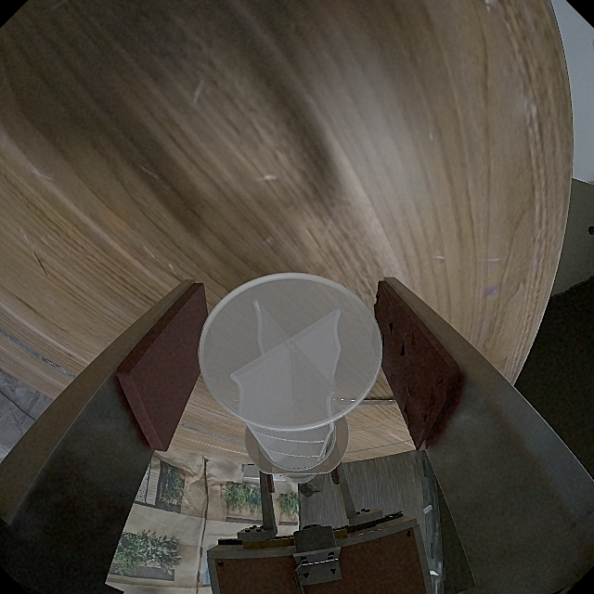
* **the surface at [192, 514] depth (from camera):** 50.6 cm
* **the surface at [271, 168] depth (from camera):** 9.1 cm
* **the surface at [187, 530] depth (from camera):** 47.0 cm
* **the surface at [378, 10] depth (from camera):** 4.7 cm
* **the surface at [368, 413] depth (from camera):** 31.4 cm
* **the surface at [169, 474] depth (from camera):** 52.3 cm
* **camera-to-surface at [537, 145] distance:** 7.2 cm
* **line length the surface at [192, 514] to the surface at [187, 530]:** 4.7 cm
